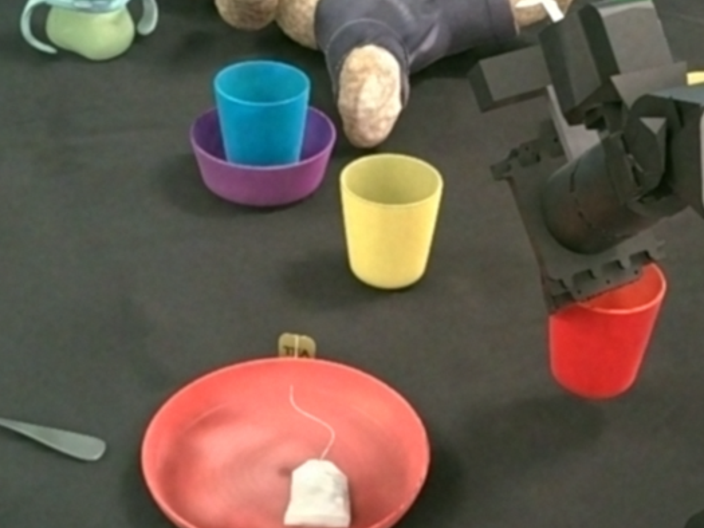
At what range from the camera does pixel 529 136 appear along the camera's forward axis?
1.35m

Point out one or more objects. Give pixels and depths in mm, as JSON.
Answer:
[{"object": "yellow cup", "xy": [400, 188], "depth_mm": 1156}, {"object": "white tea bag", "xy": [319, 484], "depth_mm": 950}, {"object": "silver fork", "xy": [61, 438], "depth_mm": 989}, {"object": "brown teddy bear", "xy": [326, 12], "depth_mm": 1399}, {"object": "blue cup", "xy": [271, 117], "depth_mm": 1205}, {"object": "red plate", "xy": [239, 511], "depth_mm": 938}]

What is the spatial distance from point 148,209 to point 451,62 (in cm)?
38.7

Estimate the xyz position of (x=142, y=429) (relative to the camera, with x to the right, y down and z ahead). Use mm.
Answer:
(-137, 110, 1007)

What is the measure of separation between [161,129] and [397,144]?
0.682 feet

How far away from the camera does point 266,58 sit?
1458 mm

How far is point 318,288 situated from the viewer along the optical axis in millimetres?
1143

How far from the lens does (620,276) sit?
88.2 centimetres

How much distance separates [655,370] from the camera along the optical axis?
106.7 cm

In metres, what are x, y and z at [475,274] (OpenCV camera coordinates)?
(0.097, 0.008, 1.164)

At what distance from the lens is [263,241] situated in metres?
1.19

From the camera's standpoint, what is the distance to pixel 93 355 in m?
1.07

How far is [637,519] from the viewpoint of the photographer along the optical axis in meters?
0.94

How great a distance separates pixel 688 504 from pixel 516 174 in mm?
257
